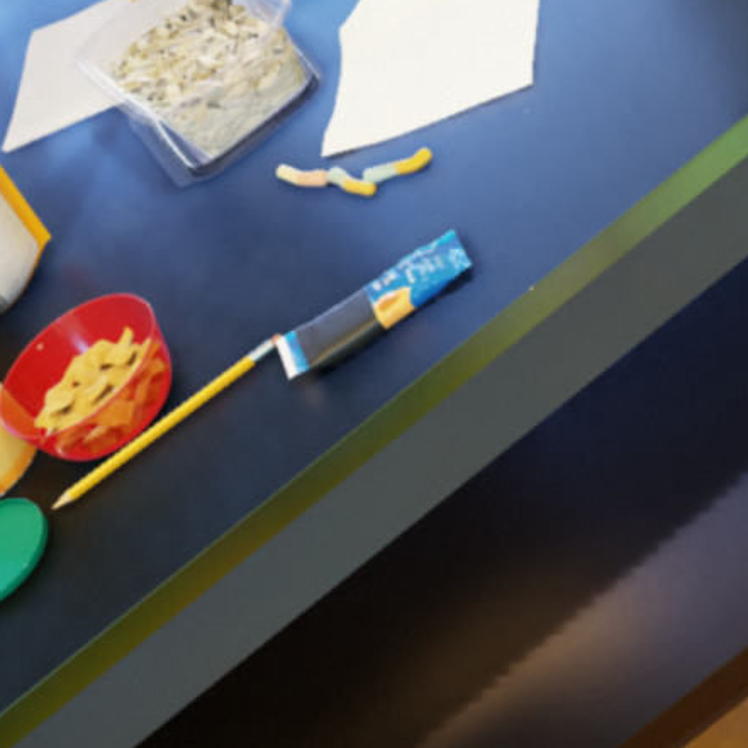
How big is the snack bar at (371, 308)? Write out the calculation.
Actual size: about 13.2 cm
Opposite edges: (285, 365), (462, 250)
Size in pixels = sqrt((462 - 285)^2 + (365 - 250)^2) = 211 px
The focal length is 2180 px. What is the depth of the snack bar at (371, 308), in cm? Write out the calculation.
Depth = focal length * actual size / size in pixels = 2180 * 13.2 / 211 = 136.4 cm
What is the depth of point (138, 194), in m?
1.623
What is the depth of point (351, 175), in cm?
150.3
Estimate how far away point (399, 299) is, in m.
1.354
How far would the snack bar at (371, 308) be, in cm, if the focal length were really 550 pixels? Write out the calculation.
Depth = focal length * actual size / size in pixels = 550 * 13.2 / 211 = 34.4 cm
